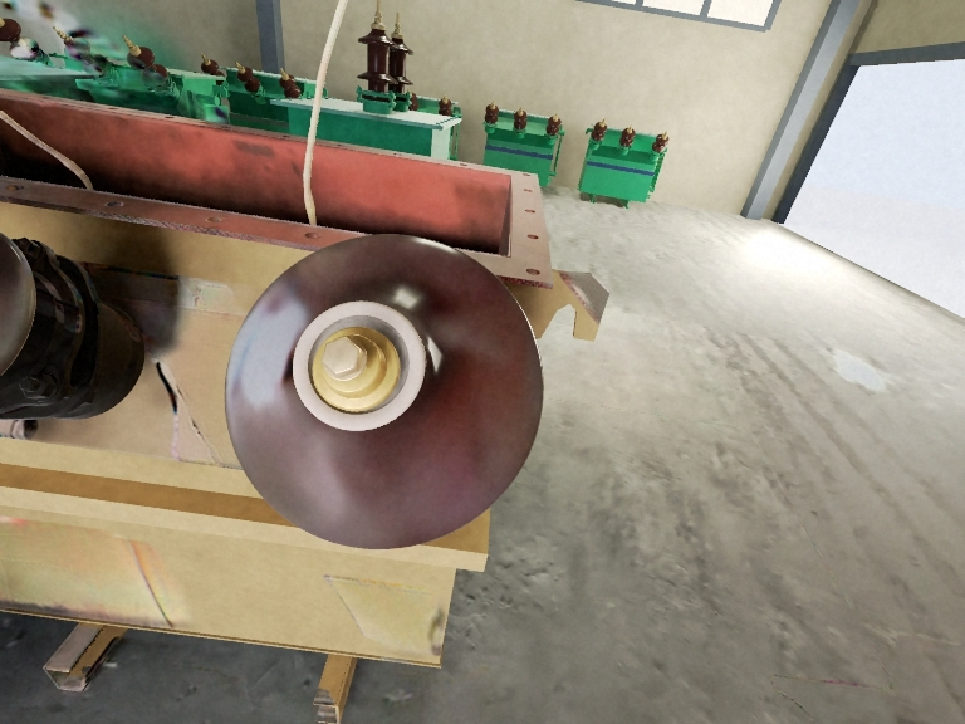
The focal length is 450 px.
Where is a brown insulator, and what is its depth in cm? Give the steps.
Pixel: (470, 459)
Edge pixels: (225, 391), (544, 391)
Size in pixels = 544 - 225 = 319 px
Actual size ≈ 12.8 cm
Depth = focal length × actual size / size in pixels = 450 × 12.8 / 319 = 18.1 cm
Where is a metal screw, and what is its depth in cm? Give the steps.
Pixel: (348, 352)
Edge pixels: (321, 358), (366, 358)
Size in pixels = 366 - 321 = 45 px
Actual size ≈ 1.2 cm
Depth = focal length × actual size / size in pixels = 450 × 1.2 / 45 = 12.0 cm
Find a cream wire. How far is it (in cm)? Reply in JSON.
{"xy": [341, 8], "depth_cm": 30.2}
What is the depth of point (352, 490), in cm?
16.6
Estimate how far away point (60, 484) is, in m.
0.562
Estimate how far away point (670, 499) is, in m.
1.291
